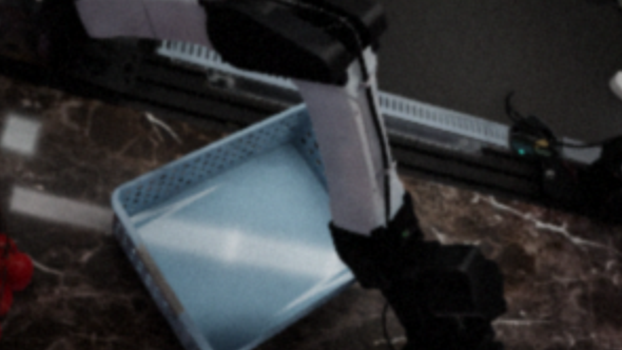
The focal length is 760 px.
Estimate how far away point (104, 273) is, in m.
0.77
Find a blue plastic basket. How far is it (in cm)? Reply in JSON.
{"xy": [222, 258], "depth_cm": 83.9}
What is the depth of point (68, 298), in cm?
73.3
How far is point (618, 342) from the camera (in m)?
1.06
